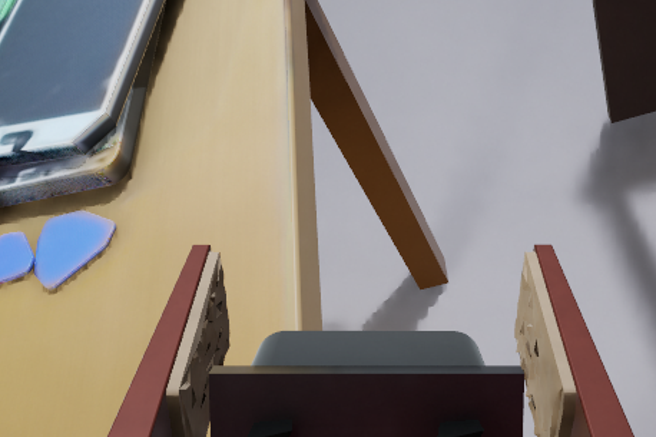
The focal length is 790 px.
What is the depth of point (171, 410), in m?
0.13
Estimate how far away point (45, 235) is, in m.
0.30
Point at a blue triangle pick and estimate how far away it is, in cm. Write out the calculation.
Pixel: (53, 257)
Edge pixels: (34, 268), (98, 216)
Size in the image = √((98 - 34)² + (268 - 216)²) = 82 px
Actual size ≈ 3.0 cm
Depth = focal length · actual size / size in the image = 790 · 3.0 / 82 = 28.9 cm
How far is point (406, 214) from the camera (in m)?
1.03
